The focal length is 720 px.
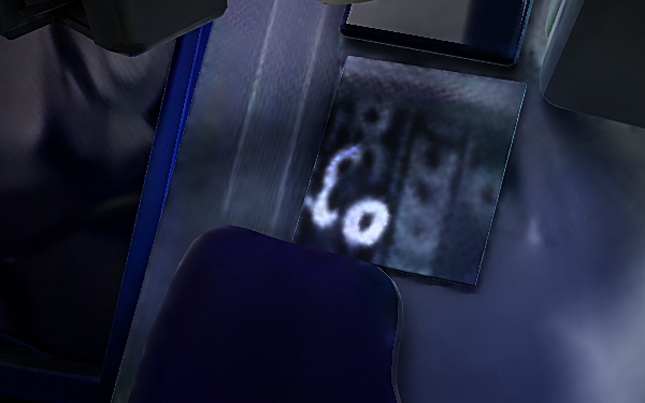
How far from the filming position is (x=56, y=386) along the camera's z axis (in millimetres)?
452

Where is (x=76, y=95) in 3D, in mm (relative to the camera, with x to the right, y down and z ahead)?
(-211, -91, 617)

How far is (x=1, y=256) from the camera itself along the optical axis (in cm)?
57.6

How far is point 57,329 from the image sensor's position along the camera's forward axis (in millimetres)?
545

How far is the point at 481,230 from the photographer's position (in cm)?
29.3

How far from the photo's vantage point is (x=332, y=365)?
0.854ft

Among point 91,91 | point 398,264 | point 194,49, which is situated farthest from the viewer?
point 91,91

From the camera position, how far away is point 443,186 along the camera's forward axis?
298 mm

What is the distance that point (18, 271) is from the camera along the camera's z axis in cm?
56.7

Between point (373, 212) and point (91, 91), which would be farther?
point (91, 91)

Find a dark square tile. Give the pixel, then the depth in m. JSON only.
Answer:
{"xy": [438, 174], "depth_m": 0.300}

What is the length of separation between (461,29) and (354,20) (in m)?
0.046

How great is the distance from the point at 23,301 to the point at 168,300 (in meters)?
0.308

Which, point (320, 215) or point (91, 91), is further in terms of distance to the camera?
point (91, 91)

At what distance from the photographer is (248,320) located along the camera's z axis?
266mm

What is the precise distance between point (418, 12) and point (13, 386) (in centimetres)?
34.2

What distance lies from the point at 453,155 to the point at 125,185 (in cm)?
41.5

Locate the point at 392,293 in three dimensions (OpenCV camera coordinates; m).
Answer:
(0.028, 0.036, 0.282)
